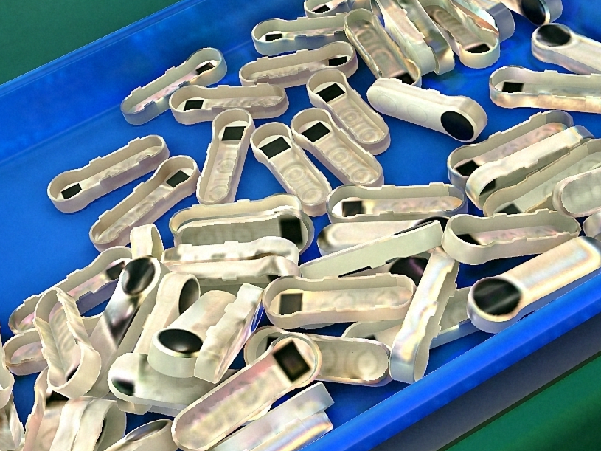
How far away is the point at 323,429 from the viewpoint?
0.280 meters

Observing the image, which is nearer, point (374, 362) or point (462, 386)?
point (462, 386)

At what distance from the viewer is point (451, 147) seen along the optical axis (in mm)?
364

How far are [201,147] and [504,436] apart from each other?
0.187 meters

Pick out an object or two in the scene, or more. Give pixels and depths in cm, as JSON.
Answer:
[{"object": "elongated plastic panel", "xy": [150, 100], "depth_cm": 42.1}]

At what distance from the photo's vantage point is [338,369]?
299mm

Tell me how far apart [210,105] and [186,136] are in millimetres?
20

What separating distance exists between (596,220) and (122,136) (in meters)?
0.218

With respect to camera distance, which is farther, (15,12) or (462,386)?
(15,12)

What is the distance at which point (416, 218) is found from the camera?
1.105 feet

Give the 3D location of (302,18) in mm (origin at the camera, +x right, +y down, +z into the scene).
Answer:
(1, -100, 425)

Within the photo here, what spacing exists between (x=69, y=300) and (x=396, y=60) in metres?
0.179

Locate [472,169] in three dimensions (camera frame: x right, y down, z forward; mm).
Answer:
(69, -23, 351)

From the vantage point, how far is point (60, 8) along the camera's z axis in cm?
48.7

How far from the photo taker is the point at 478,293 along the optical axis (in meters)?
0.297

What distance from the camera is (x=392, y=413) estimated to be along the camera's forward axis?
26.5 centimetres

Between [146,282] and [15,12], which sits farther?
[15,12]

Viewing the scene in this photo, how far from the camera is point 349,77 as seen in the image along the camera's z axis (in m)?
0.405
